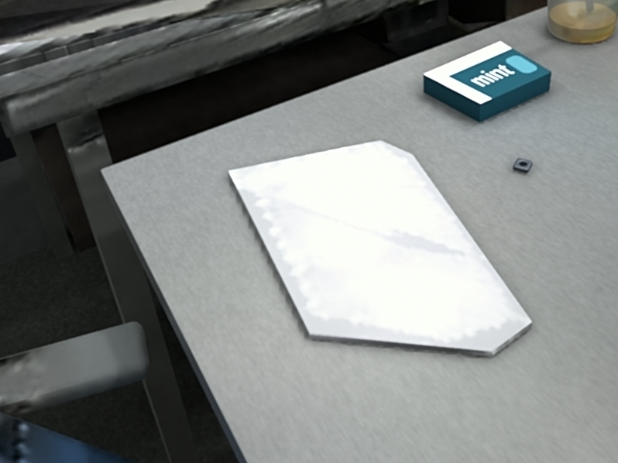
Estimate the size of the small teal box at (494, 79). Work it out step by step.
Real span ≈ 9.2 cm
Endpoints: (442, 102), (535, 62)
Span in pixels = √((535 - 442)² + (102 - 62)²) = 101 px
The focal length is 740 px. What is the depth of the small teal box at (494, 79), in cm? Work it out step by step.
Depth = focal length · real span / span in pixels = 740 · 9.2 / 101 = 67.4 cm
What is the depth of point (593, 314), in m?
0.45
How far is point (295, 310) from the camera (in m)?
0.48
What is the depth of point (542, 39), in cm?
73.7
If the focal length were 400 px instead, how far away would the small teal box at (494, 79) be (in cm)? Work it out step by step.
Depth = focal length · real span / span in pixels = 400 · 9.2 / 101 = 36.4 cm
